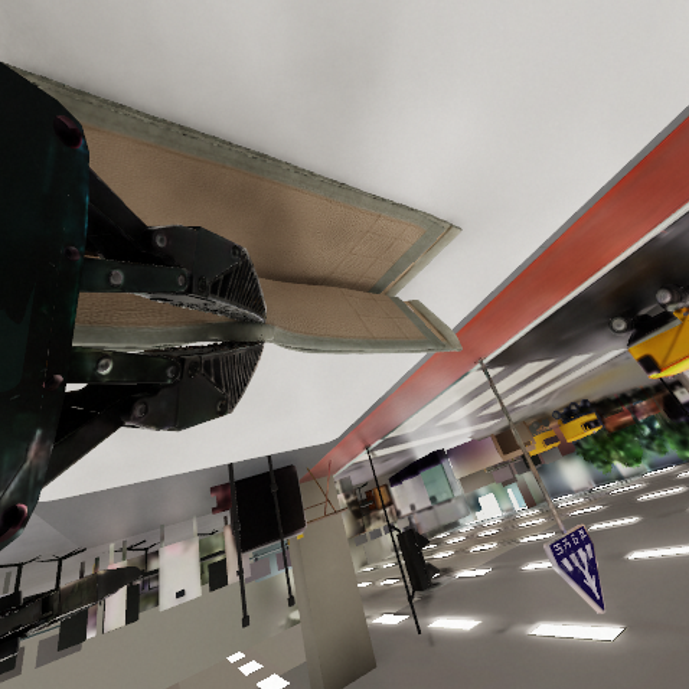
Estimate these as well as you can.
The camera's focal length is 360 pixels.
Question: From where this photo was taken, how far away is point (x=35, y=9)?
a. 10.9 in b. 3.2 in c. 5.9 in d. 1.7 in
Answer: c

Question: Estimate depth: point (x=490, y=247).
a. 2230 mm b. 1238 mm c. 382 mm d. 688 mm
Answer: c

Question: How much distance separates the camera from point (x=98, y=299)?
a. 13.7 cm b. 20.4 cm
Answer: b

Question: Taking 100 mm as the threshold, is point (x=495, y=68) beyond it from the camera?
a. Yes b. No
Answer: a

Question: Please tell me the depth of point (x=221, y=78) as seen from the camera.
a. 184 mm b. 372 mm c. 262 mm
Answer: a

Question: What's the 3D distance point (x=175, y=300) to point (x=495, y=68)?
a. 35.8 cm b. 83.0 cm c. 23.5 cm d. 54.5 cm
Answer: c

